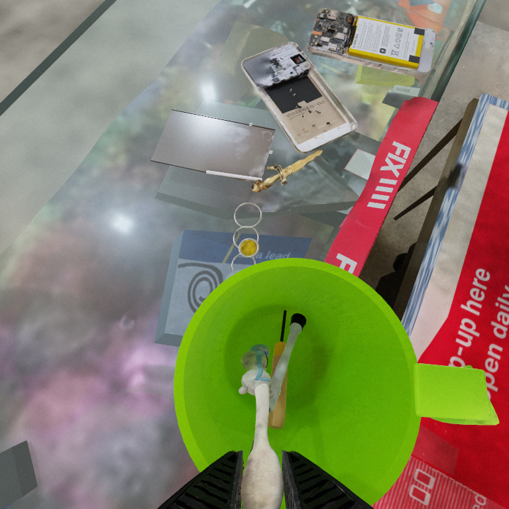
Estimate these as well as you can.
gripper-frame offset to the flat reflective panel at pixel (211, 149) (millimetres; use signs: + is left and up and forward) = (53, 183, 221)
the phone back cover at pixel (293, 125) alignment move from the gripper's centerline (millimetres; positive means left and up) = (-43, 213)
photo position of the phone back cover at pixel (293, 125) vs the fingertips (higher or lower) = higher
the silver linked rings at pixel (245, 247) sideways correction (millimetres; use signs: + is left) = 12
